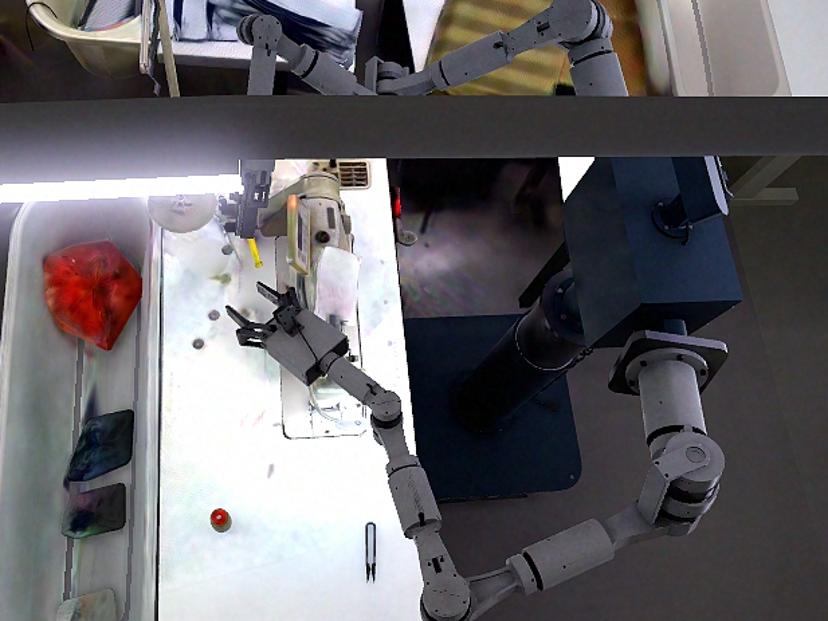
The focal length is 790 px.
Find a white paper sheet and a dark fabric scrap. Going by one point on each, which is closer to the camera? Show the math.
White paper sheet: pixel (330, 279), depth ≈ 156.3 cm
Dark fabric scrap: pixel (104, 518), depth ≈ 179.9 cm
Depths: 156.3 < 179.9
Closer to the camera: white paper sheet
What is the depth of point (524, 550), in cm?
109.6
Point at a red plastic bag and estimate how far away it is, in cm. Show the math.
Pixel: (99, 310)
Edge pixels: (45, 261), (132, 312)
Size in the image = √((132 − 45)² + (312 − 261)²) = 101 px
Physical size ≈ 23.3 cm
Depth = focal length × physical size ÷ size in the image = 790 × 23.3 ÷ 101 = 182.2 cm
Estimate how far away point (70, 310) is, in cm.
187.3
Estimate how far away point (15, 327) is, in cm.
172.7
